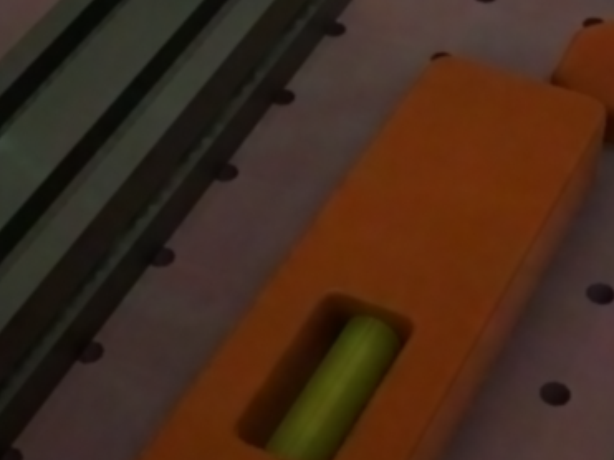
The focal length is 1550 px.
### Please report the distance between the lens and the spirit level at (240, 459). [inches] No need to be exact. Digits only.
9

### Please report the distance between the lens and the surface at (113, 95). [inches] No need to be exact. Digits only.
11

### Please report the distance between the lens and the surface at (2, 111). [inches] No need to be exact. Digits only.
11

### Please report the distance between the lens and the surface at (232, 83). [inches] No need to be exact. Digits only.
12

